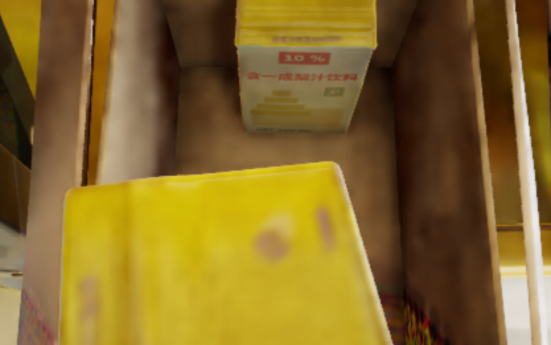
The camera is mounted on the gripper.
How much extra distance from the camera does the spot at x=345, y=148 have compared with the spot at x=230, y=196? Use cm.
~29.1 centimetres.
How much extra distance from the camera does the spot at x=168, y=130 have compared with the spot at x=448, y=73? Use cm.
~7.6 centimetres.
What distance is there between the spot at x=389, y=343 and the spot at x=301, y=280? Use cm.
~1.3 centimetres.
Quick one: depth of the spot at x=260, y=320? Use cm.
~7.6 centimetres.
